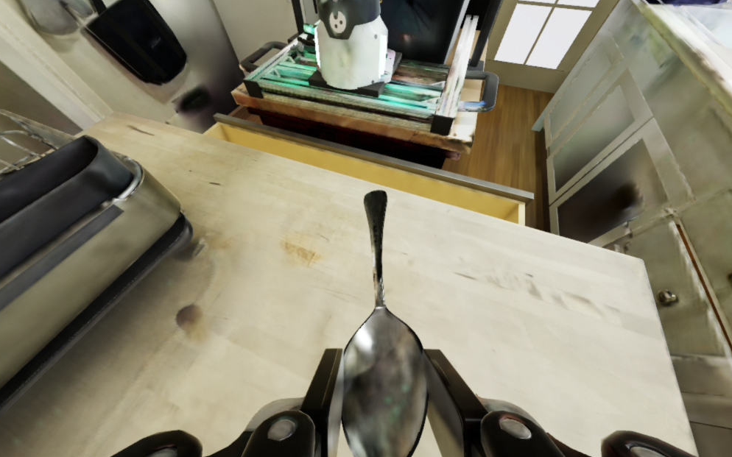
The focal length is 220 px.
| viewer distance to the silver spoon seen at 389,372 (centimeters) | 9 |
| camera-nearest of the point at 476,194 and the point at 481,46 | point at 476,194 |
| the point at 474,9 compared to the point at 715,363, nearer | point at 715,363 |
| the point at 721,284 to the point at 37,207 depth separation (centimeters) | 31 |
| distance from camera to the point at 473,57 (centimeters) | 61 |
| measured distance the point at 721,284 to the silver spoon seen at 389,372 (centimeters) | 90 |
